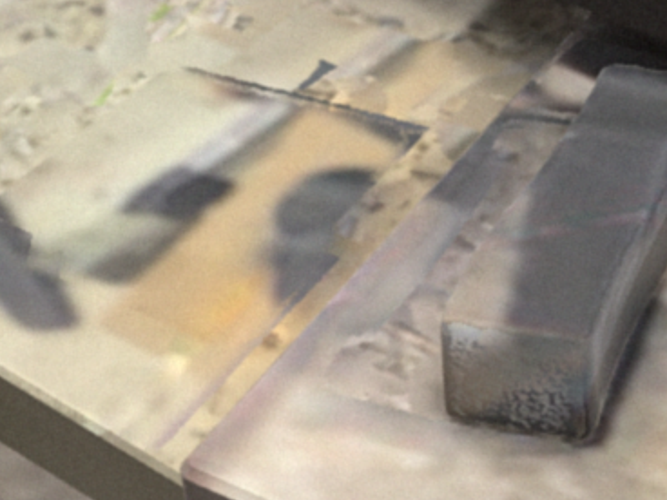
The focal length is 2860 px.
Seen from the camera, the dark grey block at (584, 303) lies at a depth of 69.3 centimetres.
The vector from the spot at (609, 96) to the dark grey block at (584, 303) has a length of 8.8 centimetres.
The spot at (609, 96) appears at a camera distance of 76.2 centimetres.
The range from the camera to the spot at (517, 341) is 68.8 centimetres.
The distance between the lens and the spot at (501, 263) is 70.8 centimetres.
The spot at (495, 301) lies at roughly 69.6 centimetres from the camera.
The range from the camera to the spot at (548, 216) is 72.4 centimetres.
